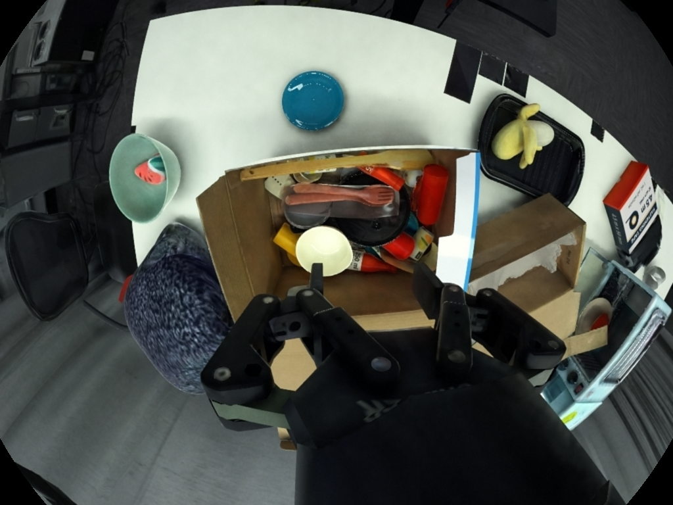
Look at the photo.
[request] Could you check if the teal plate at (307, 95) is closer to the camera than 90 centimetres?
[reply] Yes
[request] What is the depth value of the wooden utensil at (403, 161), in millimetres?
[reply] 361 millimetres
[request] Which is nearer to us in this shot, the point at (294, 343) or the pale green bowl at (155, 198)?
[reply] The point at (294, 343)
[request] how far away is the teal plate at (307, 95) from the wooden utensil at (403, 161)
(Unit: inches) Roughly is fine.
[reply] 7 inches
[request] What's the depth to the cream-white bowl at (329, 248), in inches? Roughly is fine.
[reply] 16 inches
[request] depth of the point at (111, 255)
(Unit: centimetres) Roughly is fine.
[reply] 93 centimetres
